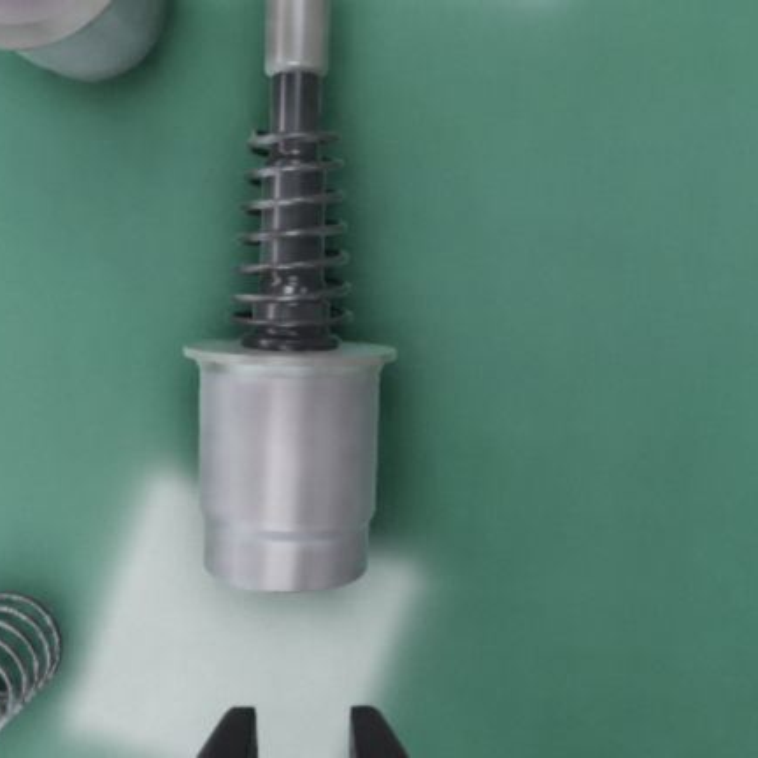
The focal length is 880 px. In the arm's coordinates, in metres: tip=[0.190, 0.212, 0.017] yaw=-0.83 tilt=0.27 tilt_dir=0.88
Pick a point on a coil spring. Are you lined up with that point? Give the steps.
Coil spring: pixel (248, 321)
Where the gripper would land: (314, 608)
Error right in the picture: about -0.008 m
Error up in the picture: about 0.049 m
Picture right, in the arm's axes = (cos(yaw), sin(yaw)) = (cos(-0.83), sin(-0.83)) = (0.675, -0.738)
Picture up, in the arm's axes = (-sin(yaw), cos(yaw)) = (0.738, 0.675)
Move = error right * picture right + error up * picture up = -0.008 * (0.675, -0.738) + 0.049 * (0.738, 0.675) = (0.031, 0.039) m
New position = tip + move = (0.190, 0.212) + (0.031, 0.039) = (0.221, 0.251) m
Length of the move = sqrt(0.031^2 + 0.039^2) = 0.050 m
Lined up (within 0.02 m)? 0.050 >= 0.02, so no
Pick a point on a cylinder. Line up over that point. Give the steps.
Cylinder: pixel (309, 527)
Where the gripper would land: (314, 608)
Error right in the picture: about 0.000 m
Error up in the picture: about 0.023 m
Picture right, in the arm's axes = (cos(yaw), sin(yaw)) = (cos(-0.83), sin(-0.83)) = (0.675, -0.738)
Picture up, in the arm's axes = (-sin(yaw), cos(yaw)) = (0.738, 0.675)
Move = error right * picture right + error up * picture up = 0.000 * (0.675, -0.738) + 0.023 * (0.738, 0.675) = (0.017, 0.016) m
New position = tip + move = (0.190, 0.212) + (0.017, 0.016) = (0.207, 0.228) m
Length of the move = sqrt(0.017^2 + 0.016^2) = 0.023 m
Lined up before the move (within 0.02 m)? 0.023 >= 0.02, so no
